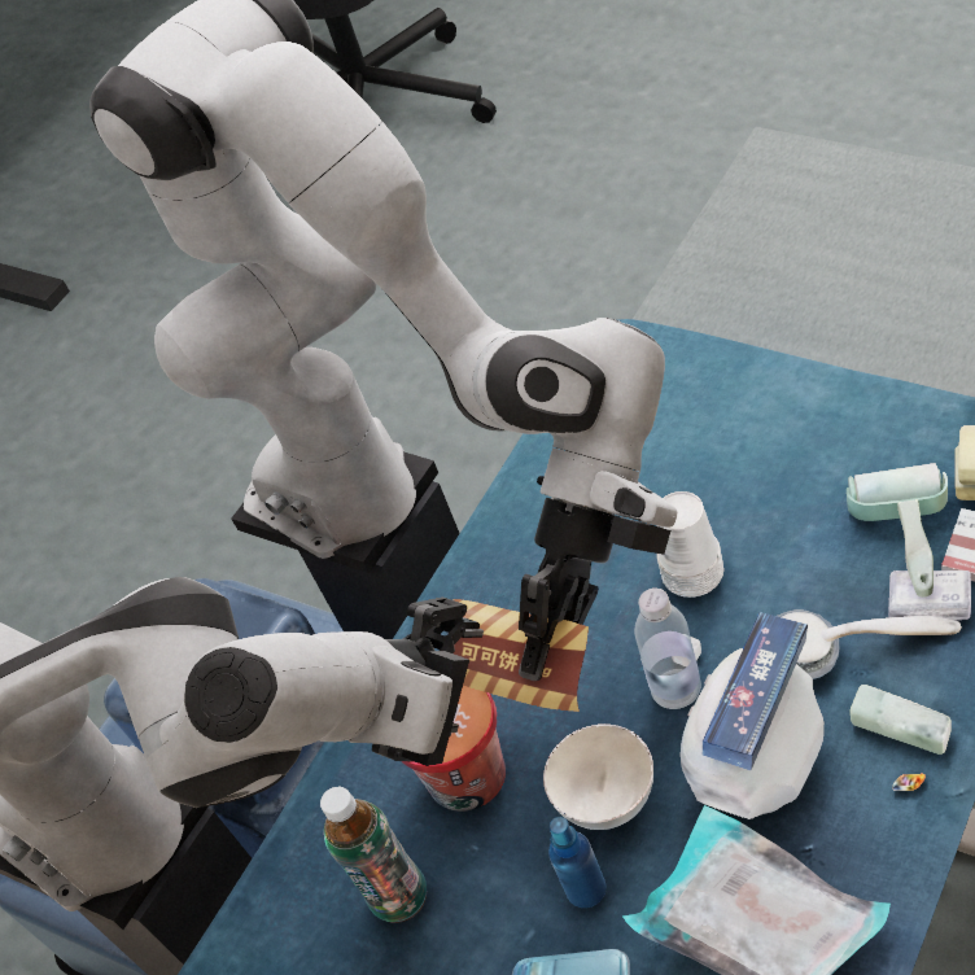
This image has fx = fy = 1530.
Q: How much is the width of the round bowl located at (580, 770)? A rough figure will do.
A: Roughly 0.1 meters
